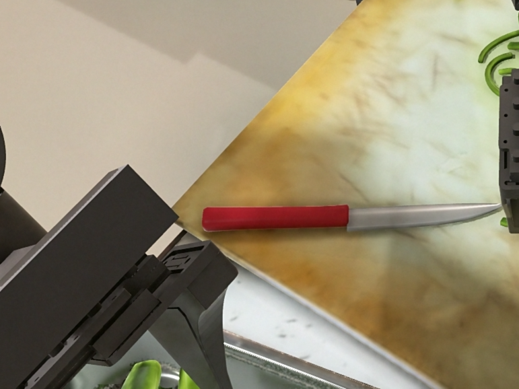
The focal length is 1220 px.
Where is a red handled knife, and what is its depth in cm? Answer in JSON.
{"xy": [371, 221], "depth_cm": 84.1}
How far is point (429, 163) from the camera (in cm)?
86.6
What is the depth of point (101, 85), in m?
2.385
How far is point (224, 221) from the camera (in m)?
0.855
